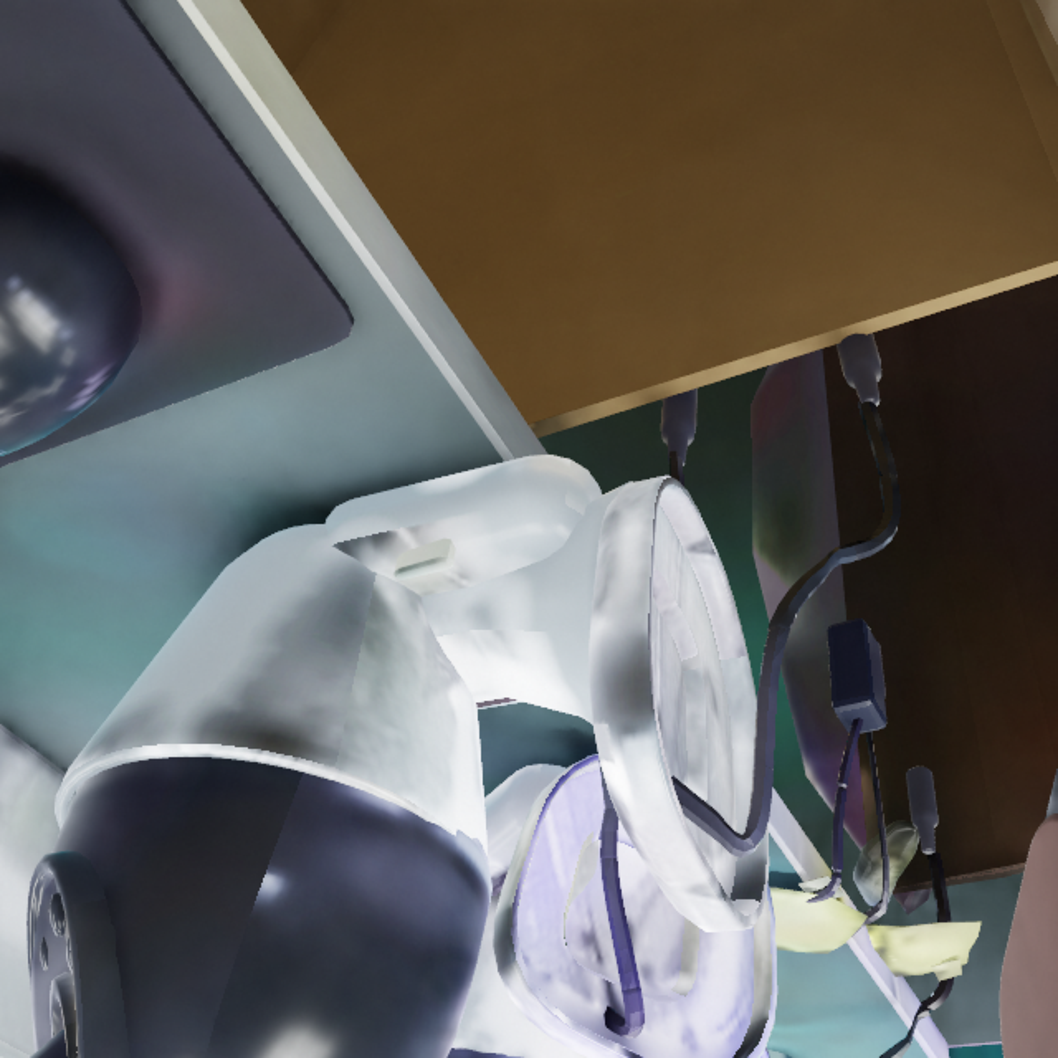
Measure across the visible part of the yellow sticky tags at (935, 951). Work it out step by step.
Actual size ~ 3.3 cm
Opposite edges: (878, 953), (968, 950)
Size in the image = sqrt((968 - 878)**2 + (953 - 950)**2) = 90 px
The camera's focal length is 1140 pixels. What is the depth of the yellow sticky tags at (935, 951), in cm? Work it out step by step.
Distance from the camera = focal length * actual size / size in the image = 1140 * 3.3 / 90 = 41.8 cm
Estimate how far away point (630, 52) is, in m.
0.598
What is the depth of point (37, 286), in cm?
22.9
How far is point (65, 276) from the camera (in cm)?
23.3
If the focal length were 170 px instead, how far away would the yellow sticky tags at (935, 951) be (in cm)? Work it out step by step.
Distance from the camera = focal length * actual size / size in the image = 170 * 3.3 / 90 = 6.2 cm
